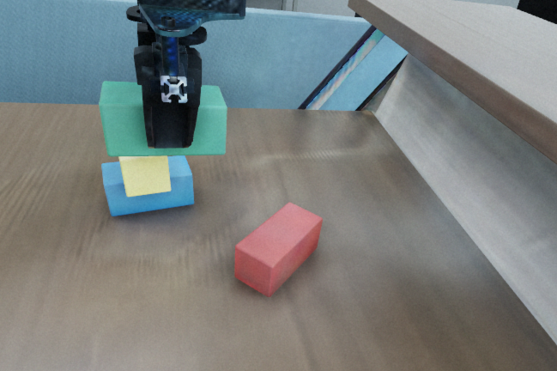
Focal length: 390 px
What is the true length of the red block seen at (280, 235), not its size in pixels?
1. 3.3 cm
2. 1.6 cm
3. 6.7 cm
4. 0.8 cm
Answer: 3
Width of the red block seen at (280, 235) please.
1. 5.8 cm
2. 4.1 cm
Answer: 2
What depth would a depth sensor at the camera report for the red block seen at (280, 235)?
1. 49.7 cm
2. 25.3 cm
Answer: 2
